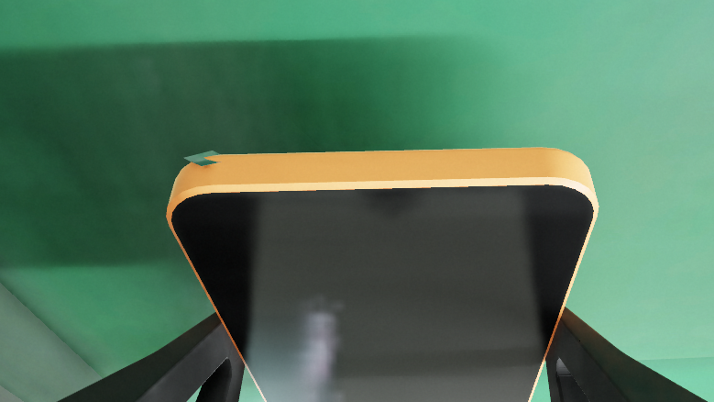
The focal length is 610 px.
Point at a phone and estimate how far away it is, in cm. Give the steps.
Position in the image: (424, 337)
Endpoints: (217, 314), (562, 310)
Span in the image = √((562 - 217)² + (314 - 310)²) = 345 px
Actual span ≈ 7.7 cm
Distance = focal length · actual span / span in the image = 610 · 7.7 / 345 = 13.6 cm
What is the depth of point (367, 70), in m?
0.135
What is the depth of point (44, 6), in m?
0.120
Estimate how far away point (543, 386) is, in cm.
28.3
